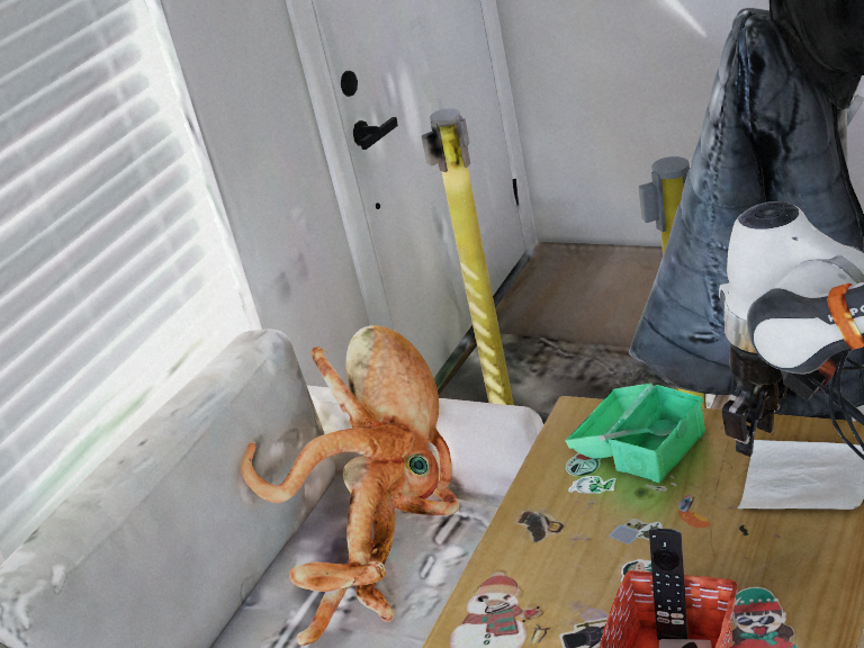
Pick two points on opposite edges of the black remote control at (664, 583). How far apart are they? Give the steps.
Real size ~ 3.9 cm
Endpoints: (652, 585), (685, 582)
Size in pixels = sqrt((685 - 652)**2 + (585 - 582)**2) = 33 px
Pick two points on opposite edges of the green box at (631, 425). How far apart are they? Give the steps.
Real size ~ 15.8 cm
Endpoints: (590, 413), (693, 443)
Size in pixels = sqrt((693 - 590)**2 + (443 - 413)**2) = 107 px
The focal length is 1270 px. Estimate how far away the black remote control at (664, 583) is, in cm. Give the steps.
Depth = focal length * real size / size in pixels = 1270 * 3.9 / 33 = 150.1 cm
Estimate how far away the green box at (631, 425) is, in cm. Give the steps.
Depth = focal length * real size / size in pixels = 1270 * 15.8 / 107 = 187.5 cm
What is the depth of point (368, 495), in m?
2.448
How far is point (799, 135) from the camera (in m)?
2.017
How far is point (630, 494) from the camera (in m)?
1.765
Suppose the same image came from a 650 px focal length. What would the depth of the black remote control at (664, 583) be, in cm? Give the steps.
Depth = focal length * real size / size in pixels = 650 * 3.9 / 33 = 76.8 cm
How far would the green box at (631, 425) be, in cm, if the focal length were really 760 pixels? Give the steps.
Depth = focal length * real size / size in pixels = 760 * 15.8 / 107 = 112.2 cm
